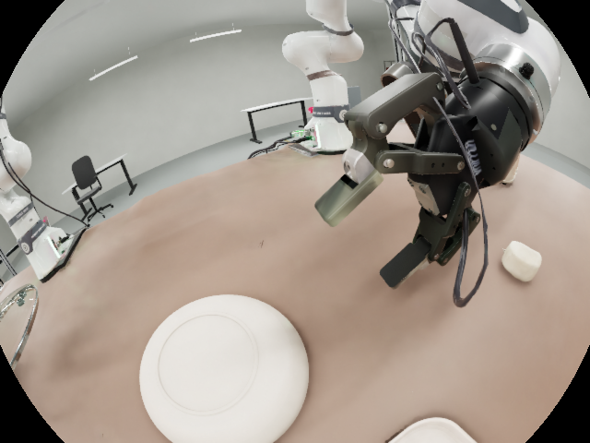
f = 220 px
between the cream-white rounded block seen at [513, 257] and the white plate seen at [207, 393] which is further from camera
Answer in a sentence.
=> Of the cream-white rounded block seen at [513, 257] and the white plate seen at [207, 393], the more remote from the camera is the cream-white rounded block.
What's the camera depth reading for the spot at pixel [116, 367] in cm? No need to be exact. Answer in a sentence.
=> In camera coordinates, the spot at pixel [116, 367] has a depth of 17 cm.
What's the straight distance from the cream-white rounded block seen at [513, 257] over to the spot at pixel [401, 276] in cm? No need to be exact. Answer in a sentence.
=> Going straight from the cream-white rounded block seen at [513, 257] to the spot at pixel [401, 276] covers 21 cm.
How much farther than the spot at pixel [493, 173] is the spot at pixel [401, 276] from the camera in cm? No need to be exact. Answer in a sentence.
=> The depth of the spot at pixel [401, 276] exceeds that of the spot at pixel [493, 173] by 5 cm.
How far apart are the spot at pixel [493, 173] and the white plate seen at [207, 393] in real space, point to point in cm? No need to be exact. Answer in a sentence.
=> In the real scene, the spot at pixel [493, 173] and the white plate seen at [207, 393] are separated by 28 cm, point to point.
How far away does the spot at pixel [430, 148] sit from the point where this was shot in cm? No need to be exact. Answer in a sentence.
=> In this image, the depth of the spot at pixel [430, 148] is roughly 11 cm.
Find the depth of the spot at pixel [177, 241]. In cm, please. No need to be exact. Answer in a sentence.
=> The z-distance from the camera to the spot at pixel [177, 241] is 40 cm.
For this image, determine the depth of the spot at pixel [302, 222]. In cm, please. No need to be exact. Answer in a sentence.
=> The distance from the camera to the spot at pixel [302, 222] is 38 cm.
